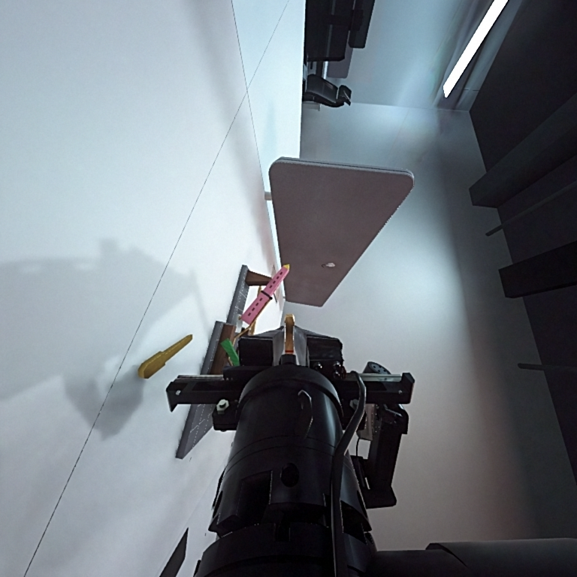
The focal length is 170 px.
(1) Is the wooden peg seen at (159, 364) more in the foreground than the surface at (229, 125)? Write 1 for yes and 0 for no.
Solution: 1
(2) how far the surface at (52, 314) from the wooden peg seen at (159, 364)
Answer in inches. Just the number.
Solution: 3.8
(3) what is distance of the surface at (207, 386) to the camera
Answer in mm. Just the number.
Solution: 122
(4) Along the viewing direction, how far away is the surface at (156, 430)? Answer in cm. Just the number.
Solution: 18.9
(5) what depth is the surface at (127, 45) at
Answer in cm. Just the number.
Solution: 10.8
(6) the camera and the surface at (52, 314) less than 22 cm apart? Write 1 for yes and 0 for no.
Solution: 1
